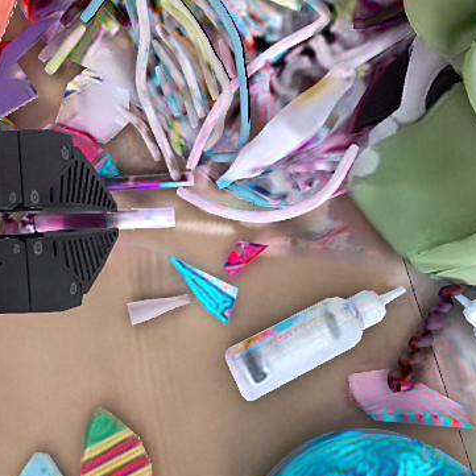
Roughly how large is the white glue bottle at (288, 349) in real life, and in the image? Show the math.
Actual size ~ 7.7 cm
Endpoints: (234, 377), (359, 314)
Size in pixels = sqrt((359 - 234)**2 + (377 - 314)**2) = 140 px
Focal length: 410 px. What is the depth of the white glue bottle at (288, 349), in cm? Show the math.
Distance from the camera = focal length * actual size / size in pixels = 410 * 7.7 / 140 = 22.6 cm
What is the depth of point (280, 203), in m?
0.273
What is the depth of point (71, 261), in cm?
16.0
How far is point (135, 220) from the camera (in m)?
0.206
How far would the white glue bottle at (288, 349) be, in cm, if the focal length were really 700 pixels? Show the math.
Distance from the camera = focal length * actual size / size in pixels = 700 * 7.7 / 140 = 38.5 cm
